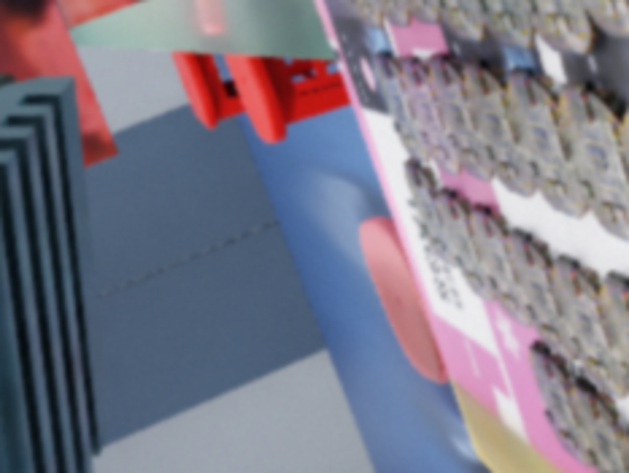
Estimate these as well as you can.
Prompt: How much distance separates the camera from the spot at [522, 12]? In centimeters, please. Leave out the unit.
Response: 48.1

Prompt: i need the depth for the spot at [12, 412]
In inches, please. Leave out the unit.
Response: 2.6

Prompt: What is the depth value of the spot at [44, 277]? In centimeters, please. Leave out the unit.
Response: 7.3

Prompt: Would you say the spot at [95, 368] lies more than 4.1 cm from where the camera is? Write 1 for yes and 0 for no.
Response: 1

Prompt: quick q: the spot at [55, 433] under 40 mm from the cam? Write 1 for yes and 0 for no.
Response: 0

